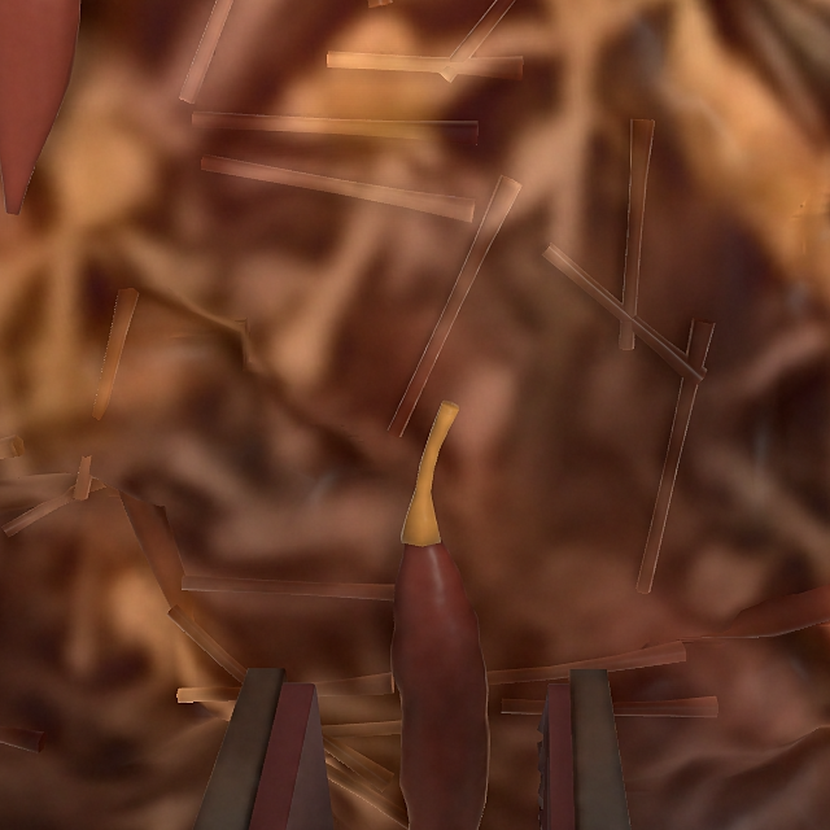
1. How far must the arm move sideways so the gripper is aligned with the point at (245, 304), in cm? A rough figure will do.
left by 2 cm
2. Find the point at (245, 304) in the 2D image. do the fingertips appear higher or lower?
lower
